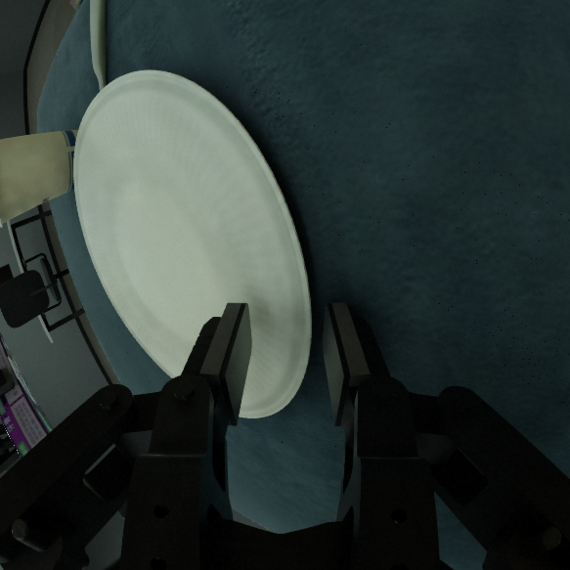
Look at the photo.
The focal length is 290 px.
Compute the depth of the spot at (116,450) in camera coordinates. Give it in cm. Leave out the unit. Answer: 6.1
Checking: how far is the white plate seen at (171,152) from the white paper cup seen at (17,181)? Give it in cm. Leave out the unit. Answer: 14.8
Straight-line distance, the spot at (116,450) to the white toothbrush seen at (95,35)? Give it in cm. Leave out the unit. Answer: 23.5
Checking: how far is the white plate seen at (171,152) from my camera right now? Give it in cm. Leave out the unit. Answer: 10.1
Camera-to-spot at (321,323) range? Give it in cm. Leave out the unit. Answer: 11.0
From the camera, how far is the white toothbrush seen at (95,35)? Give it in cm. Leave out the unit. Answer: 10.9
